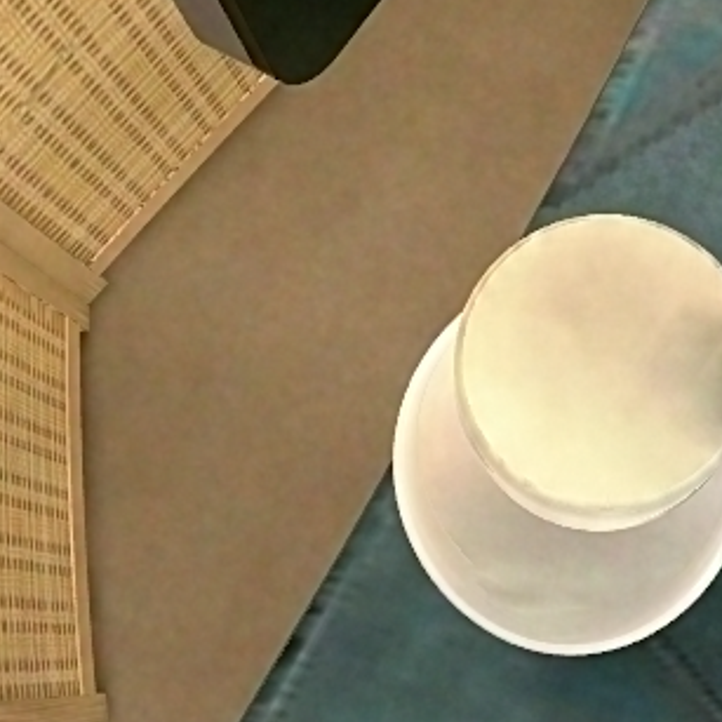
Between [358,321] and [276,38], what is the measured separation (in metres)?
1.01

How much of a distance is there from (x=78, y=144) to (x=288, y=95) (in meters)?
0.32

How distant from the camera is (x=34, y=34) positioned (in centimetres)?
79.3

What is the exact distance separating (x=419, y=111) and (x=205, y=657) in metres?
0.69

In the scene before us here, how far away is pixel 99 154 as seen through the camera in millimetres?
979

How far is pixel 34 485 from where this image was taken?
0.95 metres

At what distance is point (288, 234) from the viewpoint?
110.6cm

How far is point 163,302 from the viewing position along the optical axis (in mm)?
1119

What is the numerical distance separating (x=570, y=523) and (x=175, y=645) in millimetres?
984

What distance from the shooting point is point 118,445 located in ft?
3.55

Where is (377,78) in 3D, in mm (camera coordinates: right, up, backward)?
(21, 355, -1136)

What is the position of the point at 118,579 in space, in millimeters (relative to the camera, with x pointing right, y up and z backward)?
(-278, -257, -1040)

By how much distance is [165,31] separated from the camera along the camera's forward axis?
92.5 cm

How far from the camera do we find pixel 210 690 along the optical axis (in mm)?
985

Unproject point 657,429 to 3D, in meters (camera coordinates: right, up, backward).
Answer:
(0.028, -0.007, -0.086)

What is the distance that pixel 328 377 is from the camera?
3.444 feet
